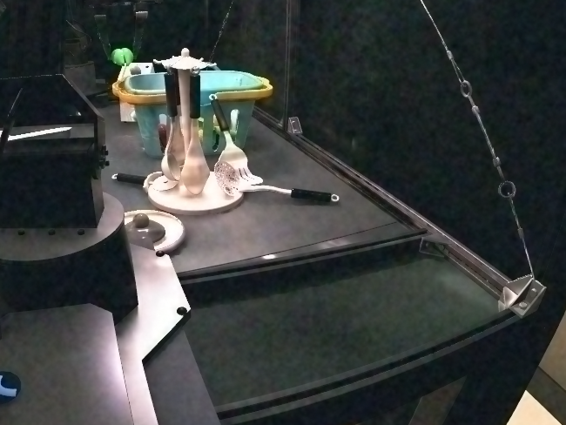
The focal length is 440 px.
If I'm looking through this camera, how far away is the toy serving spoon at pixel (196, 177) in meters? Roughly 0.589 m.
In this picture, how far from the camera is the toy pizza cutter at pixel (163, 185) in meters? About 0.616 m.
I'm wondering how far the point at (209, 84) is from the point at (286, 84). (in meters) Roughly 0.156 m in a straight line.
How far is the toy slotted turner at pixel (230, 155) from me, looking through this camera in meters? 0.665 m or so.
